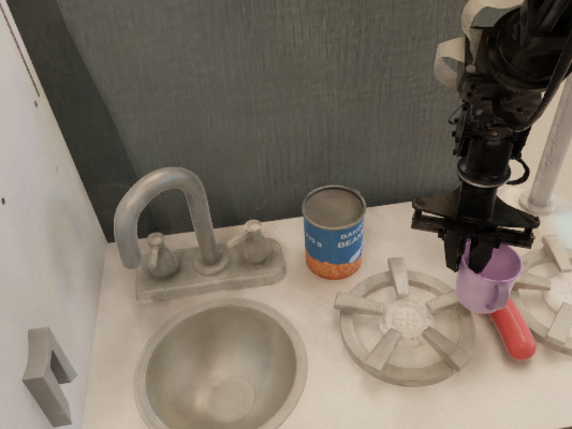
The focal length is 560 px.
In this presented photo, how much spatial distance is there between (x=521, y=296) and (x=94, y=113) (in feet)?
1.57

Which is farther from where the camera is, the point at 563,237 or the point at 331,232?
the point at 563,237

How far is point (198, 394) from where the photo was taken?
0.57 m

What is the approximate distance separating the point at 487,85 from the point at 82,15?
373 millimetres

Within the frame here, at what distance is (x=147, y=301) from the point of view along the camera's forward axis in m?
0.59

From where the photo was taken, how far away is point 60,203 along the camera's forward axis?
1.697 ft

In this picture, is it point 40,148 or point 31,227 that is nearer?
point 31,227

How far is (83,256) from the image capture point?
56.0 cm

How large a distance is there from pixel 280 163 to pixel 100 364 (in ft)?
0.98

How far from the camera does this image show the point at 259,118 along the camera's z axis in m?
0.62

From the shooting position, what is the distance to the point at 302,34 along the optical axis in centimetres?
55.4

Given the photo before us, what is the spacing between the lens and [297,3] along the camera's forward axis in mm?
530

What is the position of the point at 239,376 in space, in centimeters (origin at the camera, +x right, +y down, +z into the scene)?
(-4.8, 16.9, 58.1)

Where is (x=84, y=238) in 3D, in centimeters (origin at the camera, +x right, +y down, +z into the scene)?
(-20.4, 2.4, 57.2)

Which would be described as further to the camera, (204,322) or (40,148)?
(204,322)

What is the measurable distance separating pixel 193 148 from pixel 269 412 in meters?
0.30

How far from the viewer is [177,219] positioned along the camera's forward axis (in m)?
0.72

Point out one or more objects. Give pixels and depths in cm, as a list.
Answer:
- toy sink bowl [200, 373]: 57.9 cm
- tap handle [165, 267]: 58.1 cm
- spout [129, 204]: 47.0 cm
- red sausage [507, 321]: 51.5 cm
- can [331, 210]: 56.2 cm
